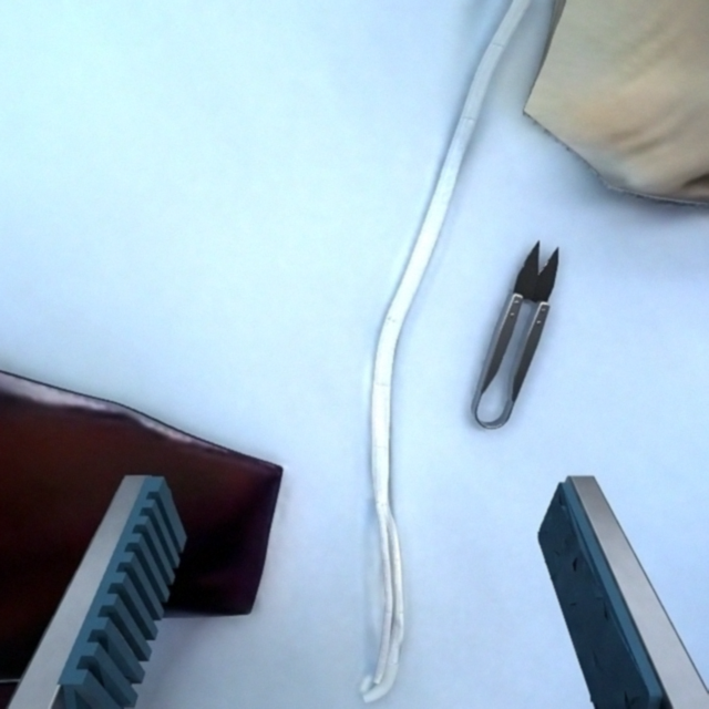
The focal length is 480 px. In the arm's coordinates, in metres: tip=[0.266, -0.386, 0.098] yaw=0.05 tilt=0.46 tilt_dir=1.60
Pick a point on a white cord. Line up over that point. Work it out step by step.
White cord: at (379, 413)
Spot straight below the gripper: (353, 366)
Offset right in the image ≈ 0.015 m
Offset up in the image ≈ -0.026 m
Image right, in the arm's axes = (cos(yaw), sin(yaw)) = (cos(0.05), sin(0.05)) = (0.999, 0.050)
Image up, in the arm's axes = (-sin(yaw), cos(yaw)) = (-0.050, 0.999)
Move = offset right × image right + offset up × image up = 0.015 × (0.999, 0.050) + (-0.026) × (-0.050, 0.999) = (0.016, -0.025) m
New position = tip + move = (0.266, -0.386) + (0.016, -0.025) = (0.282, -0.411) m
Length of the move = √(0.016² + (-0.025)²) = 0.030 m
Lined up to begin with (within 0.02 m)? 0.030 ≥ 0.02, so no
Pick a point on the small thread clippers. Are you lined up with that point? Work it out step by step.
Small thread clippers: at (530, 274)
Spot straight below the gripper: (353, 366)
Offset right in the image ≈ 0.095 m
Offset up in the image ≈ 0.051 m
Image right, in the arm's axes = (cos(yaw), sin(yaw)) = (cos(0.05), sin(0.05)) = (0.999, 0.050)
Image up, in the arm's axes = (-sin(yaw), cos(yaw)) = (-0.050, 0.999)
Move = offset right × image right + offset up × image up = 0.095 × (0.999, 0.050) + 0.051 × (-0.050, 0.999) = (0.092, 0.056) m
New position = tip + move = (0.266, -0.386) + (0.092, 0.056) = (0.358, -0.330) m
Length of the move = √(0.092² + 0.056²) = 0.108 m
Lined up (within 0.02 m)? 0.108 ≥ 0.02, so no
